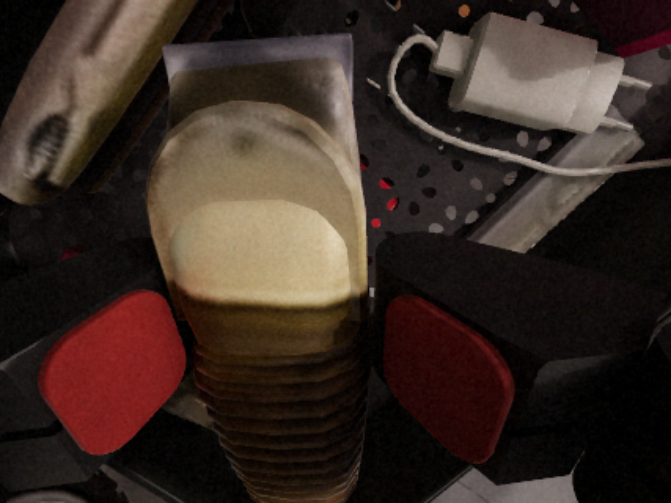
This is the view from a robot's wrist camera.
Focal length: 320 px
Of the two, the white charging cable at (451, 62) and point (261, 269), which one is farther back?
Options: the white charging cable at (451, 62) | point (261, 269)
the white charging cable at (451, 62)
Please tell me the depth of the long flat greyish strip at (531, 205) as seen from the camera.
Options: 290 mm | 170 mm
170 mm
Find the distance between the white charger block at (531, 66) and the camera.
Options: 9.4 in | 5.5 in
5.5 in
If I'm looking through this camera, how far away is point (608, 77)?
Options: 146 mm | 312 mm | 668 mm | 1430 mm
146 mm
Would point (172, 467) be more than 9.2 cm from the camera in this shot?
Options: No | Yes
Yes
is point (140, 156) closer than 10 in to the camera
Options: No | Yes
Yes
